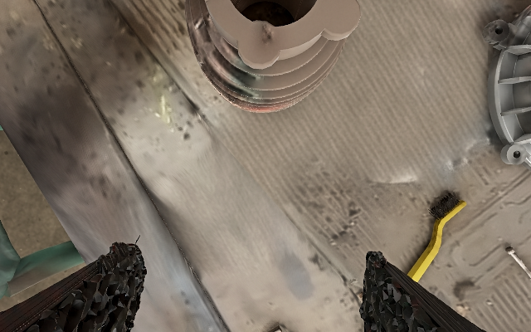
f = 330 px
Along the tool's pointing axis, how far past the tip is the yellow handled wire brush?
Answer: That'd be 168 millimeters.
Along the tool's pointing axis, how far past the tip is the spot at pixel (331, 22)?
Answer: That'd be 149 millimeters.
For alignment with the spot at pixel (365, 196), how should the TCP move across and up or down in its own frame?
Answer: Move the gripper 99 millimeters right and 107 millimeters down.
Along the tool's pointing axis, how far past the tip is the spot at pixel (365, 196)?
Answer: That'd be 204 millimeters.
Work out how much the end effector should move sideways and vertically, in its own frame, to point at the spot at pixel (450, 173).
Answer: You'd move 182 millimeters right and 87 millimeters down.
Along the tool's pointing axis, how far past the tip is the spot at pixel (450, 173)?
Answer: That'd be 217 millimeters.
